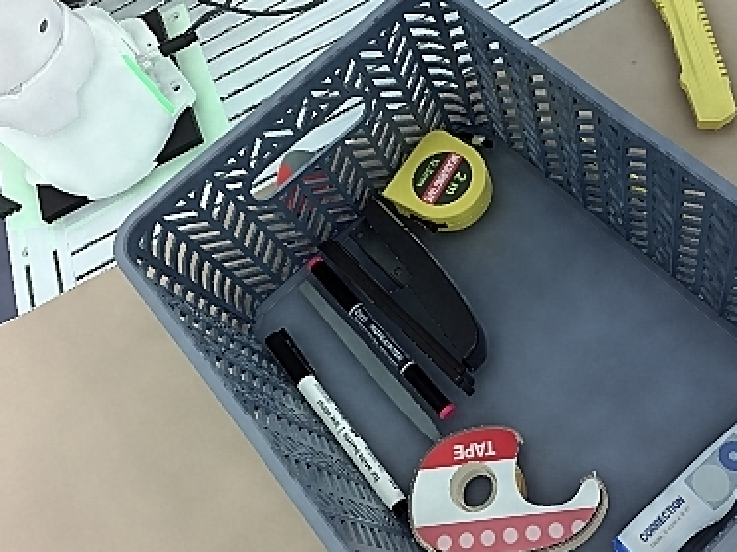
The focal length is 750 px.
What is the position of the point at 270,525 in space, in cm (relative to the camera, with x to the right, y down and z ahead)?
(-5.3, 13.9, 43.9)

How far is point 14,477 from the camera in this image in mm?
510

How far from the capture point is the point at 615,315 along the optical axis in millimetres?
415

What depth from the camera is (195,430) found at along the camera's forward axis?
480mm

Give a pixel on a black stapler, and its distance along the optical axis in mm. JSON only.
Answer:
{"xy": [424, 305], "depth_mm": 426}

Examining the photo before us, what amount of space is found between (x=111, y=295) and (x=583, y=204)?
12.81 inches

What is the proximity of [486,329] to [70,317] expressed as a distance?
0.961ft

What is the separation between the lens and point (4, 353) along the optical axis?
55.6cm

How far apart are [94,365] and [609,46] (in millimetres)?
405

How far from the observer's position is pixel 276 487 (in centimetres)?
44.7

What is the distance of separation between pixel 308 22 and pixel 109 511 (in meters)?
0.511

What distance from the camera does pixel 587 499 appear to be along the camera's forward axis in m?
0.359

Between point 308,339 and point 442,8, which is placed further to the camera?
point 308,339

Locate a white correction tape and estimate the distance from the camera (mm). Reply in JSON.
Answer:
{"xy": [694, 505], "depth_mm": 347}

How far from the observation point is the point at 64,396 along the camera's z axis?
0.523 metres

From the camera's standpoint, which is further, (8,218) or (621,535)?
(8,218)

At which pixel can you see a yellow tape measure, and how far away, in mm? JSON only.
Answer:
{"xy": [442, 196], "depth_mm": 457}

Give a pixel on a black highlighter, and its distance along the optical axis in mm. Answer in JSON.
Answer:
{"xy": [422, 386], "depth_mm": 426}

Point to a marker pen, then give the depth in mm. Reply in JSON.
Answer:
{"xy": [335, 424], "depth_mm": 431}

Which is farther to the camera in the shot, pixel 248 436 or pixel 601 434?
pixel 601 434

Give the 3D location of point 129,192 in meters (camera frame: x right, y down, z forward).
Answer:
(-0.227, -0.081, 0.760)

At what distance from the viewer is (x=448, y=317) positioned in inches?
16.44
